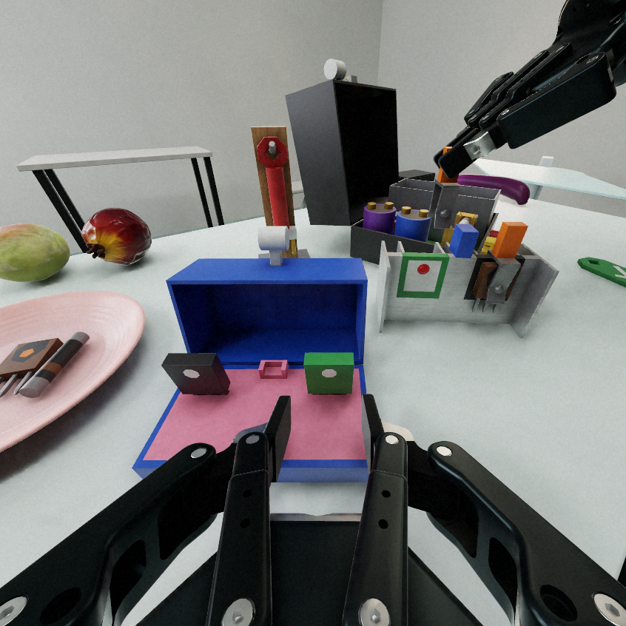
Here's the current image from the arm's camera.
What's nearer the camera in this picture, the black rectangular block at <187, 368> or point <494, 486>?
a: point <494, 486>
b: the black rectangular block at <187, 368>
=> a: point <494, 486>
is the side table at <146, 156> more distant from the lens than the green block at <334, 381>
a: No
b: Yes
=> b: Yes
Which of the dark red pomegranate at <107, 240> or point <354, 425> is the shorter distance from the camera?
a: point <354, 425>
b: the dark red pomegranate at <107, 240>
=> a: point <354, 425>
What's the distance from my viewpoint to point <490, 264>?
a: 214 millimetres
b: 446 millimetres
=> a: 214 millimetres
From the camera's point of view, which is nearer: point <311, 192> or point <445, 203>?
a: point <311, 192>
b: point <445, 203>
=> b: point <445, 203>
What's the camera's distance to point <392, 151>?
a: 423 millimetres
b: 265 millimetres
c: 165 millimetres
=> a: 423 millimetres
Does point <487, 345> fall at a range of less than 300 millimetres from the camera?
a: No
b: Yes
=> b: Yes
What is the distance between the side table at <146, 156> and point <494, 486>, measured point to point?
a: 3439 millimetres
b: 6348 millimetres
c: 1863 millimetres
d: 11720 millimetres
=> c: 1863 millimetres
